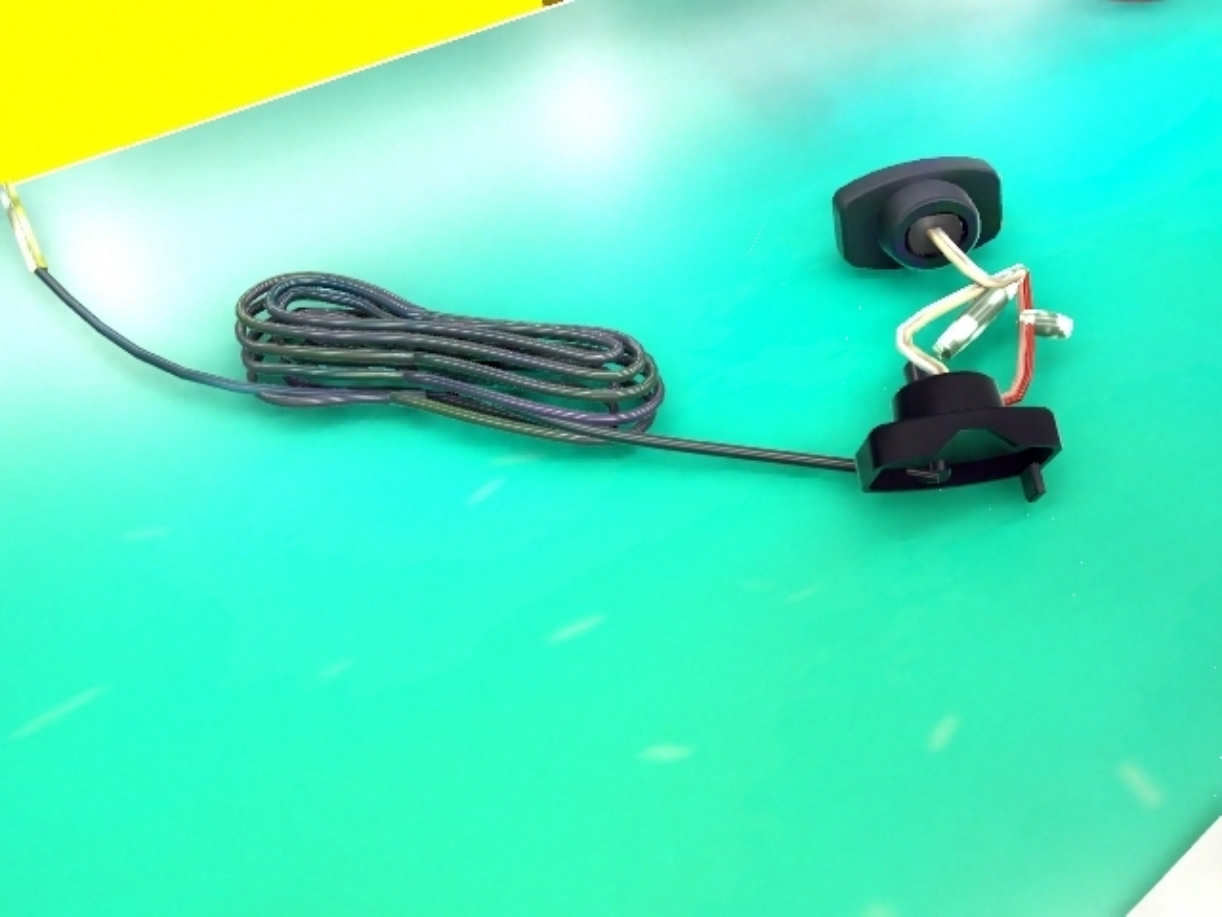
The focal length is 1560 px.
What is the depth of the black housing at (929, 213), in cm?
48.6
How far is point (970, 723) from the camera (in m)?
0.375
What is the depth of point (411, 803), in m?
0.371
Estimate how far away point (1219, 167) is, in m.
0.513
